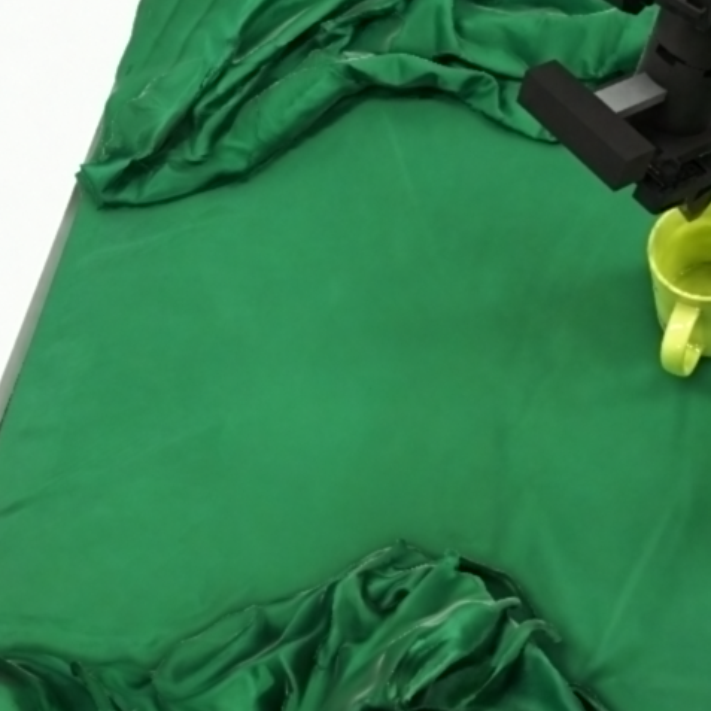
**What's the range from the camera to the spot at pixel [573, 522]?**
106.5 centimeters

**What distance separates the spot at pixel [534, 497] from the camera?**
107.6 centimeters

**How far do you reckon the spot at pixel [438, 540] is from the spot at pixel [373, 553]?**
5.0 centimeters

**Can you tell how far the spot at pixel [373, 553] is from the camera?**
107.8 centimeters

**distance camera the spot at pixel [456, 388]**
113.5 centimeters

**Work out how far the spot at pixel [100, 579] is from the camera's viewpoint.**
113.7 centimeters

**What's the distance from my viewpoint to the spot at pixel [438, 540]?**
108.4 centimeters

